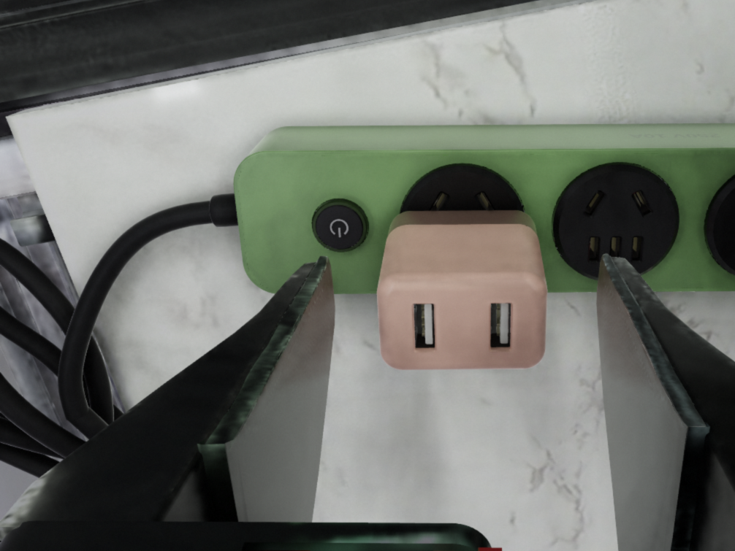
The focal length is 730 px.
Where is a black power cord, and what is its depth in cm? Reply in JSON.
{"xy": [149, 231], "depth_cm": 22.7}
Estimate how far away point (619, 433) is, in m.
0.141
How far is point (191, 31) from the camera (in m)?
0.234
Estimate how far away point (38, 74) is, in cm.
23.6
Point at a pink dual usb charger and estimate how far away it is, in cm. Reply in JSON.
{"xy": [454, 291], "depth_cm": 16.8}
